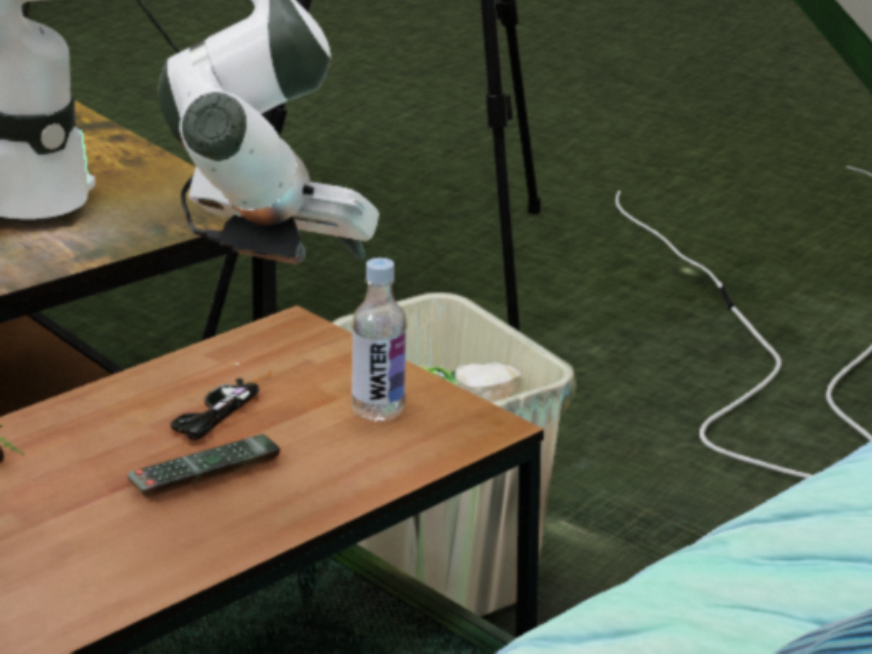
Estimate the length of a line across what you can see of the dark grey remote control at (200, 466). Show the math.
Physical span ≈ 17.9 cm
Edge pixels: (133, 486), (275, 445)
Span in the image = sqrt((275 - 133)^2 + (486 - 445)^2) = 148 px
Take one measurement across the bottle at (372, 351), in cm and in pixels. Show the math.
Physical span ≈ 6.2 cm
Edge pixels: (353, 351), (405, 351)
Span in the image = 405 - 353 = 52 px
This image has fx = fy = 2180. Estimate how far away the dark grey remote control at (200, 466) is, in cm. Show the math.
Distance from the camera = focal length * physical span / span in the image = 2180 * 17.9 / 148 = 263.7 cm
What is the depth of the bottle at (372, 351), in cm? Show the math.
Distance from the camera = focal length * physical span / span in the image = 2180 * 6.2 / 52 = 259.9 cm
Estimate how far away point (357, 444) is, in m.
2.59
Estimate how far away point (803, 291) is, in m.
4.09
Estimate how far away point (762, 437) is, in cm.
357.9
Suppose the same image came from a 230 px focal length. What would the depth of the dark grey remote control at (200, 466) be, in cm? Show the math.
Distance from the camera = focal length * physical span / span in the image = 230 * 17.9 / 148 = 27.8 cm
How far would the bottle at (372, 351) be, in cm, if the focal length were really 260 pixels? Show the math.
Distance from the camera = focal length * physical span / span in the image = 260 * 6.2 / 52 = 31.0 cm
